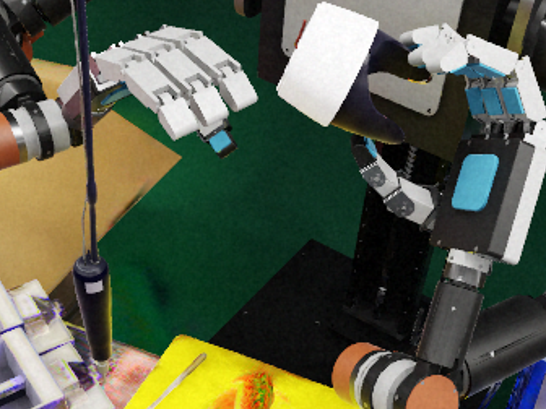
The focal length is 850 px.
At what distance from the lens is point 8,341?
1006 mm

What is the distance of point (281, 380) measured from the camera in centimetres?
106.6

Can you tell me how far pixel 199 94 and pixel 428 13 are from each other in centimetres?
32.3

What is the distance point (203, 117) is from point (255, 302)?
1.029m

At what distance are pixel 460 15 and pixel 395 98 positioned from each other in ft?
0.475

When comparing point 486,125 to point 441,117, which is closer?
point 486,125

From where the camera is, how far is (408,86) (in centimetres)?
103.6

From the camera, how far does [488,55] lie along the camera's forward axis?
0.761m

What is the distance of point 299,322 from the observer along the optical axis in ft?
5.733

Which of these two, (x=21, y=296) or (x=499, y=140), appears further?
(x=21, y=296)

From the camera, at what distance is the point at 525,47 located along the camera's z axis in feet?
3.050

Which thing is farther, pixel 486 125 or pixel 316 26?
pixel 486 125

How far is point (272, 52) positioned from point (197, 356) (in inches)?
16.20

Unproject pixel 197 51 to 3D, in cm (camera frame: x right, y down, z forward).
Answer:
(-7.2, -14.8, 82.8)

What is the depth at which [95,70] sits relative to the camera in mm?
870

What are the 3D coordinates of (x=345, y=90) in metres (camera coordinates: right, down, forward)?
(0.066, -0.104, 0.775)

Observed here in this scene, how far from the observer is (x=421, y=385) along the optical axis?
2.605 feet

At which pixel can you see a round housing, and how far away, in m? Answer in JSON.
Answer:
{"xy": [353, 39], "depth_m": 0.774}
